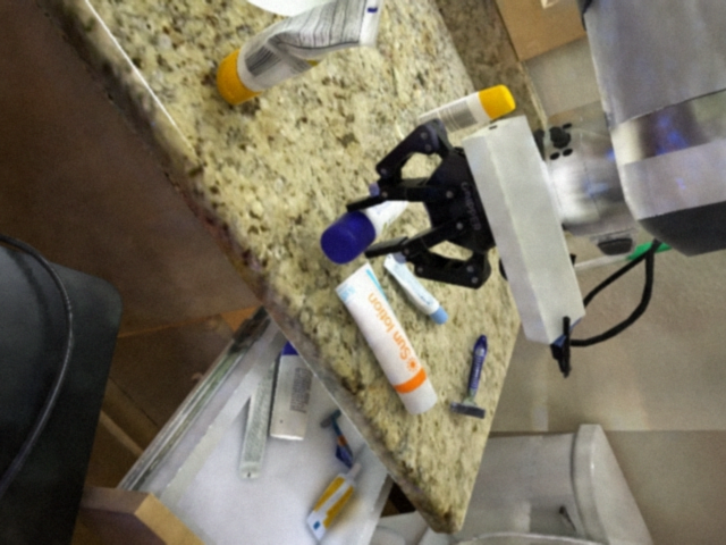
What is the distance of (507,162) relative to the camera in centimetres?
31.9

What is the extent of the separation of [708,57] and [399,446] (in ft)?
1.454

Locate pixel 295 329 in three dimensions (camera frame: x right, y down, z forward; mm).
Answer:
(-60, 50, 502)

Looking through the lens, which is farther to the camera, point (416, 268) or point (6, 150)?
point (6, 150)

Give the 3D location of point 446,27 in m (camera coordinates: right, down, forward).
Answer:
(0.122, -0.358, 0.836)

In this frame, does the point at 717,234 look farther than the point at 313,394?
No

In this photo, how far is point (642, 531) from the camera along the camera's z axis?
1.324 m

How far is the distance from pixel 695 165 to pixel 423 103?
0.533 metres

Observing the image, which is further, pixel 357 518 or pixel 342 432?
pixel 342 432

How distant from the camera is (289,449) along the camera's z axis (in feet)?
2.039

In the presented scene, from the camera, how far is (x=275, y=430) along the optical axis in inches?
23.03

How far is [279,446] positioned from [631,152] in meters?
0.474

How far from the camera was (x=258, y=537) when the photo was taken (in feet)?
1.864

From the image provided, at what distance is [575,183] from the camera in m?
0.353

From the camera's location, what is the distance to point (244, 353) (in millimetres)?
556

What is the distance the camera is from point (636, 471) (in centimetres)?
132.2

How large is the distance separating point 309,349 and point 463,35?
1.836 feet
